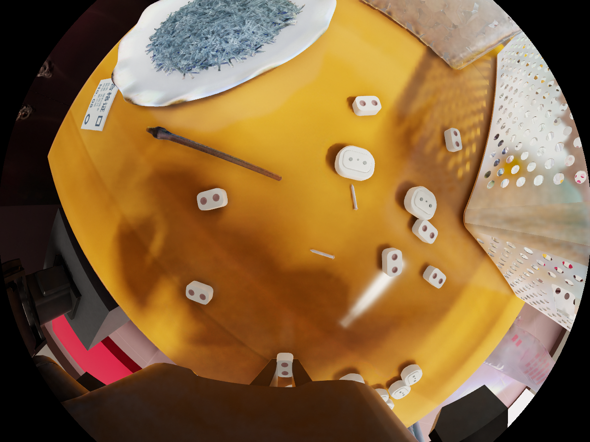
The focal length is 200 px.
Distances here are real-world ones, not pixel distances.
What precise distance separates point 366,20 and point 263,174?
17.0cm

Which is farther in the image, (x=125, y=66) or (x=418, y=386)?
(x=418, y=386)

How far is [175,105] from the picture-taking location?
0.378 feet

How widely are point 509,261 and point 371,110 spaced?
15.3 centimetres

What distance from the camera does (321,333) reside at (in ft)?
0.415

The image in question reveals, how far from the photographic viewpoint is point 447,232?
12.2cm

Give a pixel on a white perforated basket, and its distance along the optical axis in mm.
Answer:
(525, 214), 58 mm

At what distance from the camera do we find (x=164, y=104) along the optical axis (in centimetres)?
9.2

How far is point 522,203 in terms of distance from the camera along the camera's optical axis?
2.41 inches

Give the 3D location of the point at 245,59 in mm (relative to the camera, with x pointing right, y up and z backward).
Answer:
(-34, 112, -108)

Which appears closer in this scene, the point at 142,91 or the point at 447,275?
the point at 142,91

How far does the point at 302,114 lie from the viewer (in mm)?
117

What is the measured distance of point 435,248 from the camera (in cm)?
12.3

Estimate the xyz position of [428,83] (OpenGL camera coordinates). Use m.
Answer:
(0.109, 0.112, -0.114)

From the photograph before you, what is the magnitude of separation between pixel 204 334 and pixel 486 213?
0.216 meters

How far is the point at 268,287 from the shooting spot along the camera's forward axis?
0.407ft

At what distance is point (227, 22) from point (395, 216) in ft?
0.597
